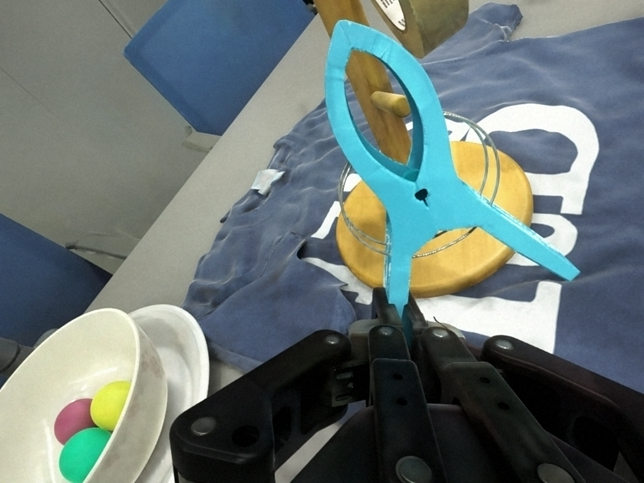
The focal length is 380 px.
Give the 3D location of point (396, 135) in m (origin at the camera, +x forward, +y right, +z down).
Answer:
(0.255, 0.051, -0.072)

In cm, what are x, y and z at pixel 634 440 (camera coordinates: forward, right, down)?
(8.5, 7.1, 4.5)

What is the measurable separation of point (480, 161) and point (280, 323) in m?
0.217

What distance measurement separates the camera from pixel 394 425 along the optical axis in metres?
0.079

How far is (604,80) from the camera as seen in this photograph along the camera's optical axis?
12.91 inches

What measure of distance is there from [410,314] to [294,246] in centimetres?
23.4

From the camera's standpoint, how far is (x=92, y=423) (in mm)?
319

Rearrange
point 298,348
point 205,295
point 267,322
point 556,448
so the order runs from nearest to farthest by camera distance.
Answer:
point 556,448, point 298,348, point 267,322, point 205,295

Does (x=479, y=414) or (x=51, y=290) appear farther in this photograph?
(x=51, y=290)

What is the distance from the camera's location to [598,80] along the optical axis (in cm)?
33.2

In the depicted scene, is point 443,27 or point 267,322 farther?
point 267,322

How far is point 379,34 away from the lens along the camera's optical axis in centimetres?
10.7

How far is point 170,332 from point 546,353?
348mm

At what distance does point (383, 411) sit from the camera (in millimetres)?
83

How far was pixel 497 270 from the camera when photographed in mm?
269

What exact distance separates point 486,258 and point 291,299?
6.06 inches

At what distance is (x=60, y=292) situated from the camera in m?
0.806
